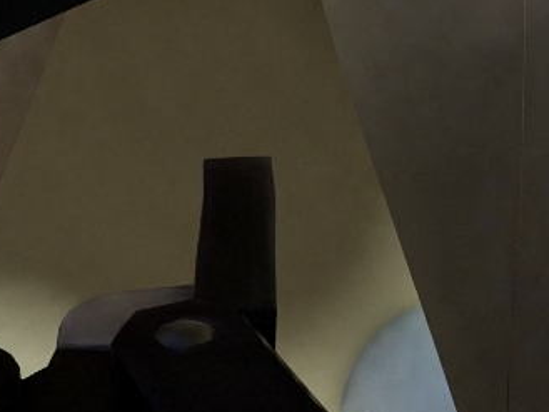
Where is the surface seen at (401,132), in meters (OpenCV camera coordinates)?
(0.029, -0.017, 0.355)

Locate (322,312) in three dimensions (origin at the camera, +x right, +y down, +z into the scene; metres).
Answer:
(0.021, 0.046, 0.669)

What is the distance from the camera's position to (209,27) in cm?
60.4

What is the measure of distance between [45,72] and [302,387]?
0.506 meters

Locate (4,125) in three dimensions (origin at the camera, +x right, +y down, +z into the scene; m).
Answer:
(-0.109, -0.032, 0.616)

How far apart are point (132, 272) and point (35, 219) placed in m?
0.048

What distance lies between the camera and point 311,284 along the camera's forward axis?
2.171 ft

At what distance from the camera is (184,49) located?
60.8 centimetres

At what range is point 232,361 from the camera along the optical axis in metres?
0.118

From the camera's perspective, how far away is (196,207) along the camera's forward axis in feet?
2.100

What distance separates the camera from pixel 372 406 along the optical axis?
64.7 cm

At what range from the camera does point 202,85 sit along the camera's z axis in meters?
0.615

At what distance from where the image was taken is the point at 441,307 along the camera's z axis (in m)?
0.292

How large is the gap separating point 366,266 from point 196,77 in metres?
0.115

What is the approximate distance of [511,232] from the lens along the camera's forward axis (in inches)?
11.20
